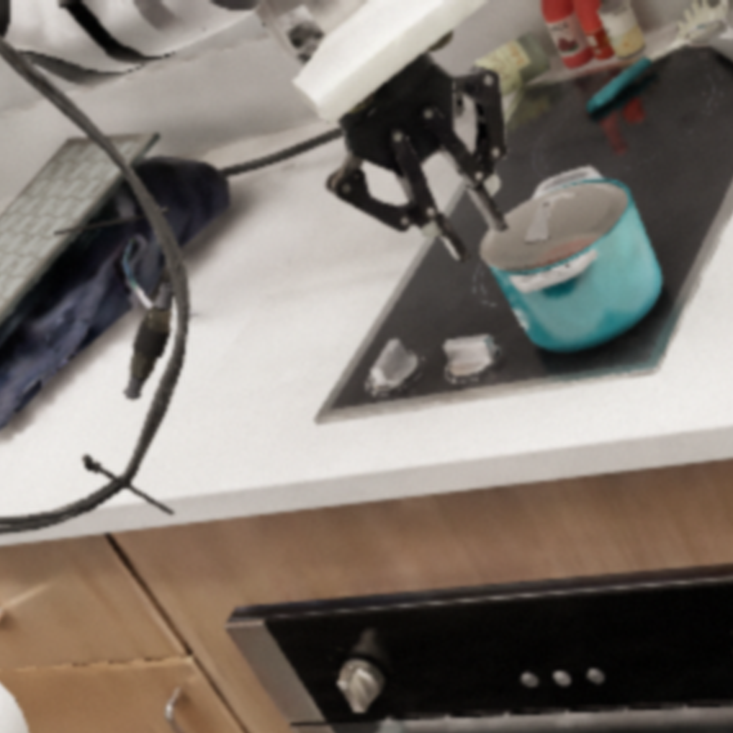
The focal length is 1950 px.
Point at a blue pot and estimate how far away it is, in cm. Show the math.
Position in the image: (559, 312)
Endpoints: (506, 300), (642, 224)
Size in the image = sqrt((642 - 506)^2 + (300 - 224)^2) = 156 px
True size: about 11.1 cm
Distance from the camera = focal length * true size / size in the image = 1950 * 11.1 / 156 = 138.8 cm
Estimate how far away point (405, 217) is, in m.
1.307
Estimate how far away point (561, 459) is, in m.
1.369
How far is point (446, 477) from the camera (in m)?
1.427
